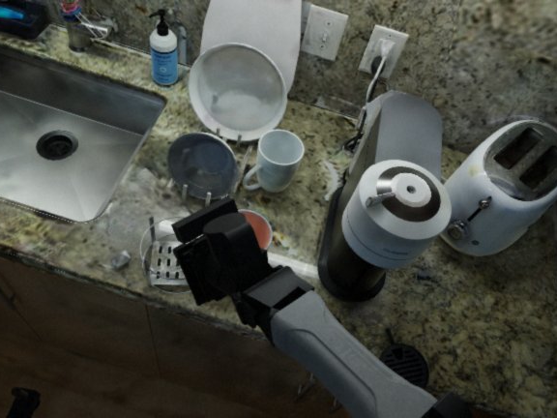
- sensor-to-point at (325, 176) distance: 1.051 meters
- the blue soap bottle near (163, 44) depth value: 1.030 meters
- depth to the metal dish rack near (153, 277): 0.844 meters
